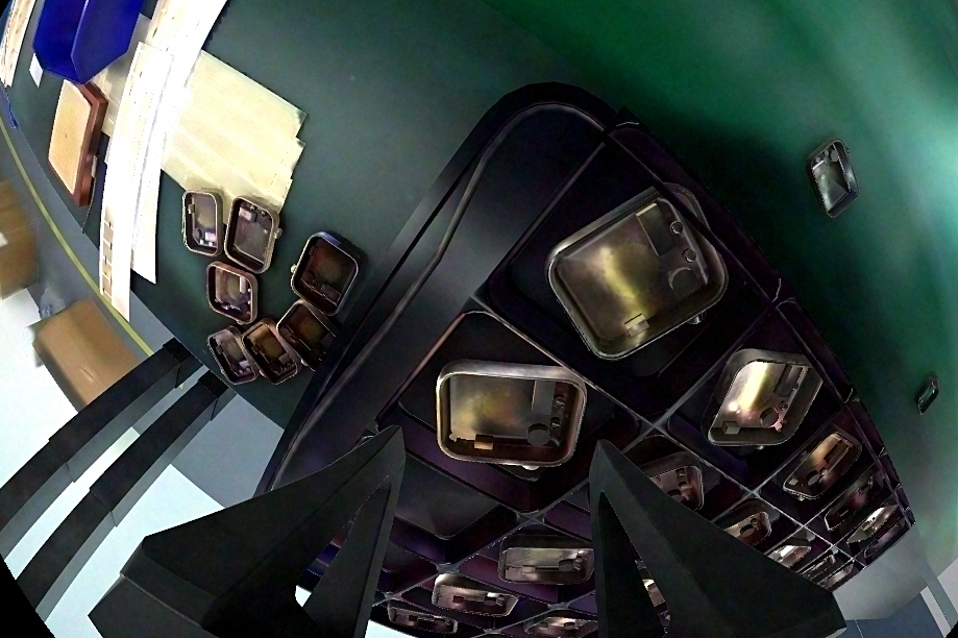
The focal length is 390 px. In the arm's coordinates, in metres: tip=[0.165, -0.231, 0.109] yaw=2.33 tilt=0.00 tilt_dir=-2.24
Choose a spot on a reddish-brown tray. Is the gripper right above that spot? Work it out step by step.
Reddish-brown tray: at (83, 175)
Where the gripper would land: (502, 405)
Offset right in the image ~ -0.384 m
Offset up in the image ~ 0.086 m
Image right, in the arm's axes = (cos(yaw), sin(yaw)) = (cos(2.33), sin(2.33)) = (-0.688, 0.725)
Image up, in the arm's axes = (-sin(yaw), cos(yaw)) = (-0.725, -0.688)
Move = offset right * image right + offset up * image up = -0.384 * (-0.688, 0.725) + 0.086 * (-0.725, -0.688) = (0.202, -0.338) m
New position = tip + move = (0.165, -0.231) + (0.202, -0.338) = (0.367, -0.569) m
Length of the move = sqrt(0.202**2 + (-0.338)**2) = 0.394 m
Lined up (within 0.02 m)? 0.394 >= 0.02, so no
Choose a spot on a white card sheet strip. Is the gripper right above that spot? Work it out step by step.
White card sheet strip: at (114, 207)
Where the gripper would land: (502, 405)
Offset right in the image ~ -0.337 m
Offset up in the image ~ 0.051 m
Image right, in the arm's axes = (cos(yaw), sin(yaw)) = (cos(2.33), sin(2.33)) = (-0.688, 0.725)
Image up, in the arm's axes = (-sin(yaw), cos(yaw)) = (-0.725, -0.688)
Move = offset right * image right + offset up * image up = -0.337 * (-0.688, 0.725) + 0.051 * (-0.725, -0.688) = (0.195, -0.279) m
New position = tip + move = (0.165, -0.231) + (0.195, -0.279) = (0.360, -0.510) m
Length of the move = sqrt(0.195**2 + (-0.279)**2) = 0.340 m
Lined up (within 0.02 m)? 0.340 >= 0.02, so no
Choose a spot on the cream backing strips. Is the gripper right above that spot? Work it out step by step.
Cream backing strips: at (234, 123)
Where the gripper would land: (502, 405)
Offset right in the image ~ -0.181 m
Offset up in the image ~ 0.100 m
Image right, in the arm's axes = (cos(yaw), sin(yaw)) = (cos(2.33), sin(2.33)) = (-0.688, 0.725)
Image up, in the arm's axes = (-sin(yaw), cos(yaw)) = (-0.725, -0.688)
Move = offset right * image right + offset up * image up = -0.181 * (-0.688, 0.725) + 0.100 * (-0.725, -0.688) = (0.052, -0.200) m
New position = tip + move = (0.165, -0.231) + (0.052, -0.200) = (0.217, -0.431) m
Length of the move = sqrt(0.052**2 + (-0.200)**2) = 0.207 m
Lined up (within 0.02 m)? 0.207 >= 0.02, so no
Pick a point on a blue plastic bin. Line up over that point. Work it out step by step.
Blue plastic bin: at (125, 48)
Where the gripper would land: (502, 405)
Offset right in the image ~ -0.315 m
Offset up in the image ~ 0.184 m
Image right, in the arm's axes = (cos(yaw), sin(yaw)) = (cos(2.33), sin(2.33)) = (-0.688, 0.725)
Image up, in the arm's axes = (-sin(yaw), cos(yaw)) = (-0.725, -0.688)
Move = offset right * image right + offset up * image up = -0.315 * (-0.688, 0.725) + 0.184 * (-0.725, -0.688) = (0.083, -0.355) m
New position = tip + move = (0.165, -0.231) + (0.083, -0.355) = (0.248, -0.586) m
Length of the move = sqrt(0.083**2 + (-0.355)**2) = 0.365 m
Lined up to begin with (within 0.02 m)? 0.365 >= 0.02, so no
